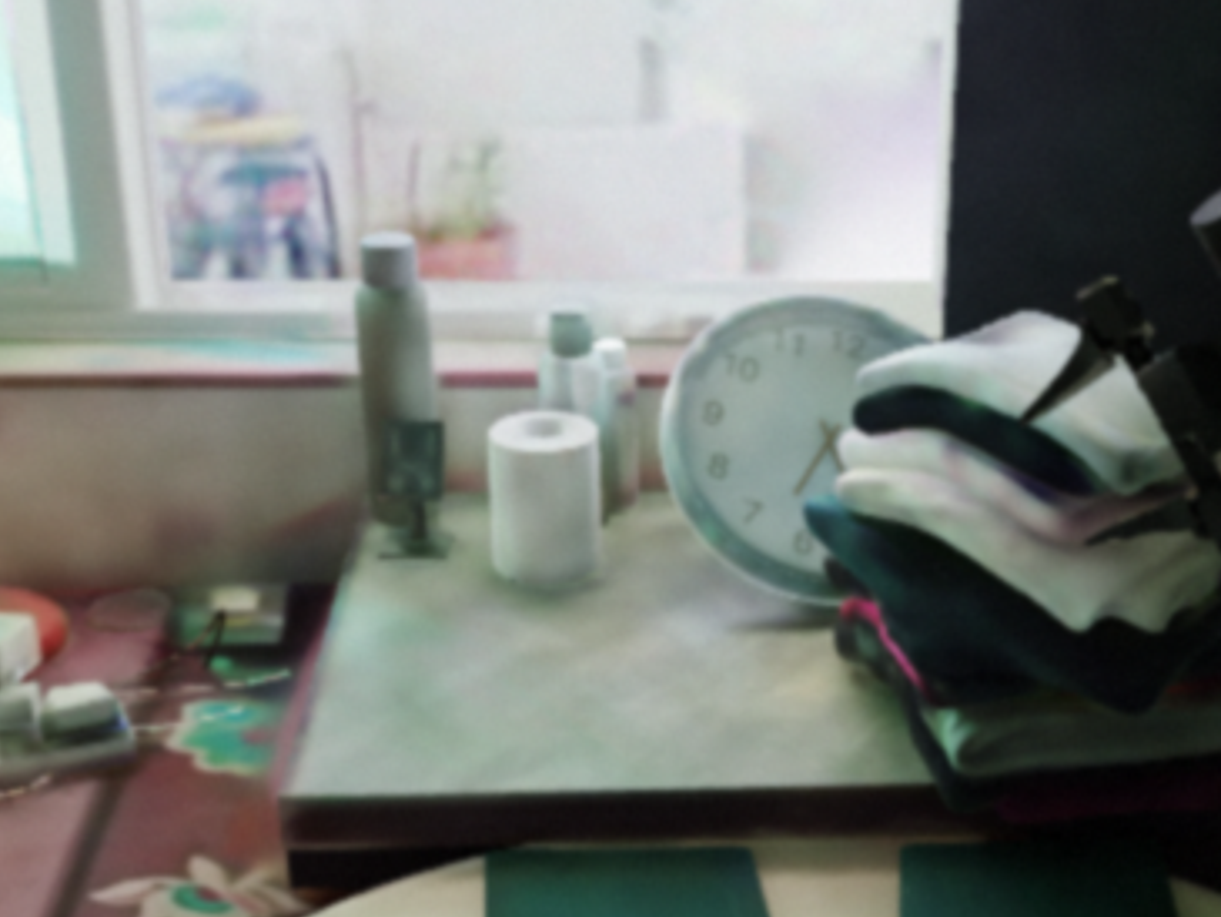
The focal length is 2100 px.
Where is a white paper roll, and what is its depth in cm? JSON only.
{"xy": [540, 530], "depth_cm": 188.4}
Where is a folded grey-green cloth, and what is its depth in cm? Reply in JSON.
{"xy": [1052, 721], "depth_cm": 152.7}
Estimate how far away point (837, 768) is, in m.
1.617
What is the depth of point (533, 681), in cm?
173.7
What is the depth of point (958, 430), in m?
1.509
